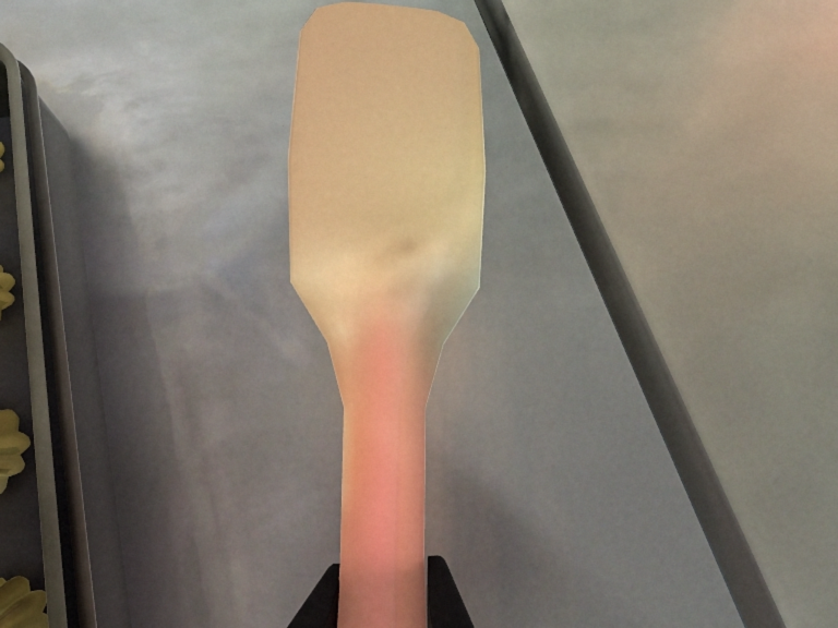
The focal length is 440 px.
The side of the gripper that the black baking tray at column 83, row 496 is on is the left.
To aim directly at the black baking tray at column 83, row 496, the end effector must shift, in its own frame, down.
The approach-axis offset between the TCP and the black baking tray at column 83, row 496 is 4.8cm.
